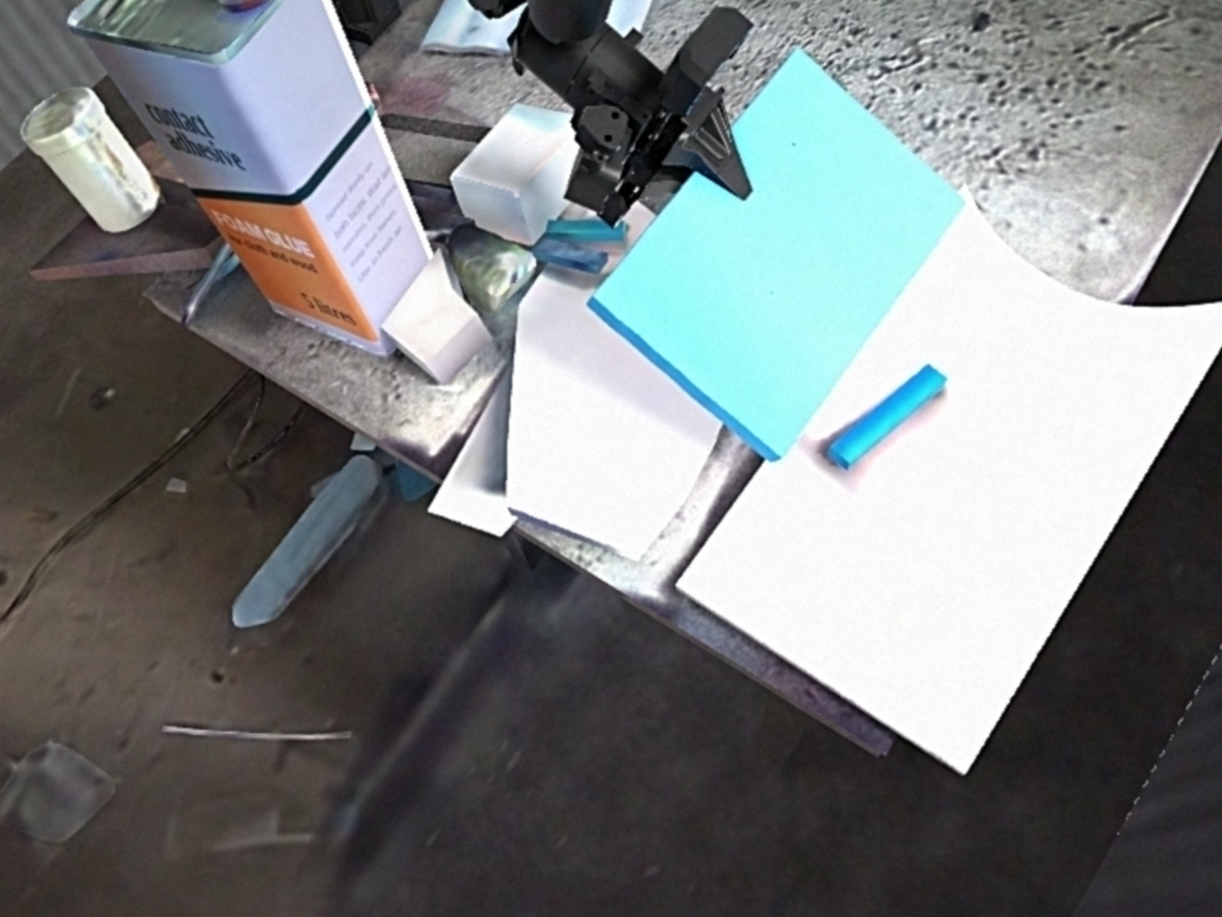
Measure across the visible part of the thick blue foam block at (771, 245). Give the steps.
Actual span ~ 18.2 cm
Edges: (689, 177), (874, 330)
Span in pixels = sqrt((874 - 689)**2 + (330 - 177)**2) = 240 px
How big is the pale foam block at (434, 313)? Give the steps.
Actual span ~ 9.0 cm
Edges: (409, 288), (476, 355)
Span in pixels = sqrt((476 - 409)**2 + (355 - 288)**2) = 95 px
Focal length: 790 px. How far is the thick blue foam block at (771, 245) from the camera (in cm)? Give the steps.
Distance = focal length * actual span / span in pixels = 790 * 18.2 / 240 = 59.9 cm
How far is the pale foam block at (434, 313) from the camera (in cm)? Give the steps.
Distance = focal length * actual span / span in pixels = 790 * 9.0 / 95 = 74.8 cm
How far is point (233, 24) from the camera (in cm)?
52.2
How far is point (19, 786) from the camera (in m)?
1.790
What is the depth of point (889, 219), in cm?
61.2
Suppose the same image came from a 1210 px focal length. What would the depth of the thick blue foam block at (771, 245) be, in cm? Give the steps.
Distance = focal length * actual span / span in pixels = 1210 * 18.2 / 240 = 91.8 cm
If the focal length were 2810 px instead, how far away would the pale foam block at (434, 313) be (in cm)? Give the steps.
Distance = focal length * actual span / span in pixels = 2810 * 9.0 / 95 = 266.2 cm
